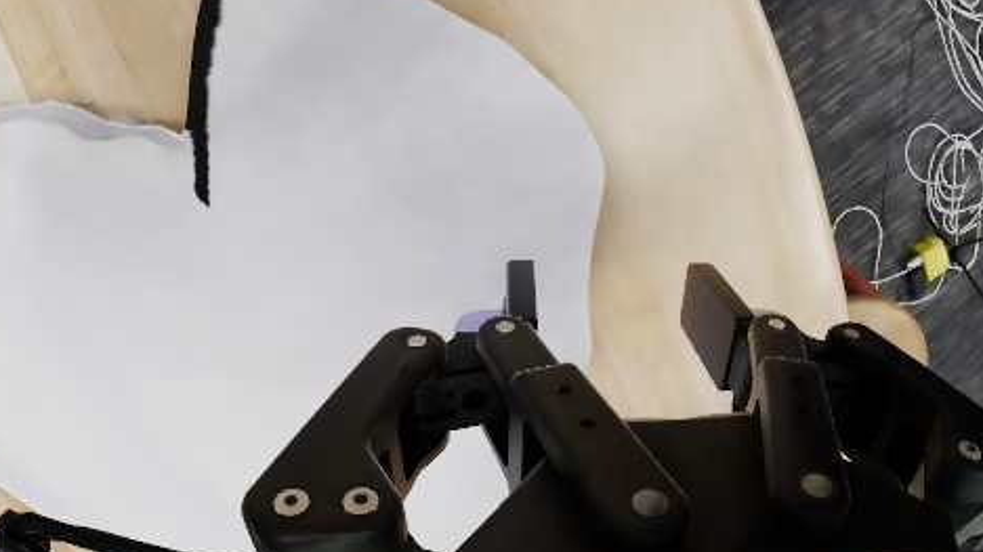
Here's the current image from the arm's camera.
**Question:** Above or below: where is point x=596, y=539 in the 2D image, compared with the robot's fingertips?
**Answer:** In the 2D image, point x=596, y=539 is below the robot's fingertips.

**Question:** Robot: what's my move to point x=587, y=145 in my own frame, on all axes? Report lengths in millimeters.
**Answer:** Estimate: 5 mm to the left, 38 mm up and 24 mm forward.

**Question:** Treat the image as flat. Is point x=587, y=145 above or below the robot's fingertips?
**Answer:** In the image, point x=587, y=145 is above the robot's fingertips.

